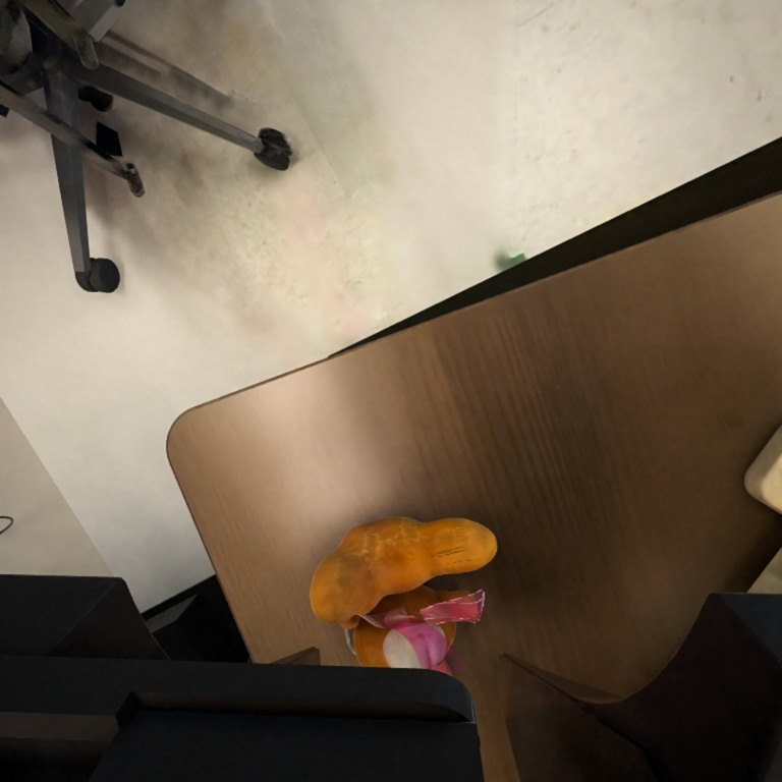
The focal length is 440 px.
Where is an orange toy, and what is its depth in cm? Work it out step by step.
Location: (373, 581)
Endpoints: (311, 581), (483, 600)
Span in pixels = √((483 - 311)² + (600 - 581)²) = 173 px
Actual span ≈ 5.5 cm
Distance = focal length · actual span / span in pixels = 440 · 5.5 / 173 = 14.0 cm
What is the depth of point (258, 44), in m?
0.83
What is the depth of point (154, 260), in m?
0.88
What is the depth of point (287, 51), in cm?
82.6
